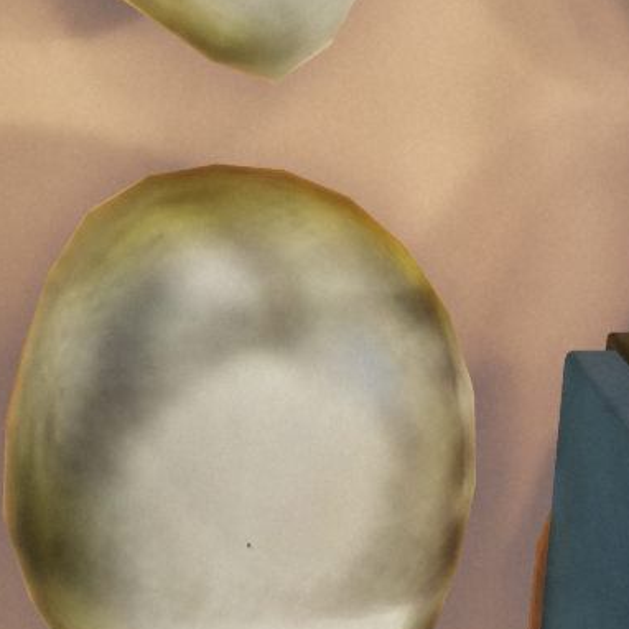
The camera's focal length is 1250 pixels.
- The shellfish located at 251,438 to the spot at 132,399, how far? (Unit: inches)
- 0.3 inches.
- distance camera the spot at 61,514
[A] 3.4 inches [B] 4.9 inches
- A
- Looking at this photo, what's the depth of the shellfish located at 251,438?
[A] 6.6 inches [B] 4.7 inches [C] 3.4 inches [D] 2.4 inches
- C
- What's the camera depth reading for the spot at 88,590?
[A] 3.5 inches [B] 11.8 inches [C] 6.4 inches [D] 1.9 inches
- A
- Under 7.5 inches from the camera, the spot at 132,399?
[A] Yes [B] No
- A
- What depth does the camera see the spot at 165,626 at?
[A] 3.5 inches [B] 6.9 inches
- A
